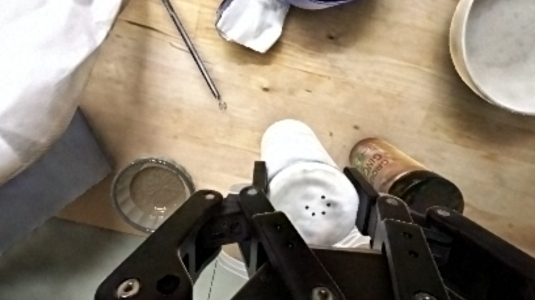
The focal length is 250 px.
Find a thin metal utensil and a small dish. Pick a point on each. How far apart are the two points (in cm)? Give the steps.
Thin metal utensil: at (213, 89), depth: about 26.2 cm
Small dish: at (148, 199), depth: about 28.7 cm
Offset in the image plane: about 14.4 cm
Depth offset = 28.7 - 26.2 = 2.5 cm
Total distance = sqrt(offset in the image plane^2 + depth offset^2) = sqrt(14.4^2 + 2.5^2) = 14.6 cm
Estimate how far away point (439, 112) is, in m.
0.27
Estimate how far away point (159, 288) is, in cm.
6.8
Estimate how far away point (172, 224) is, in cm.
9.0
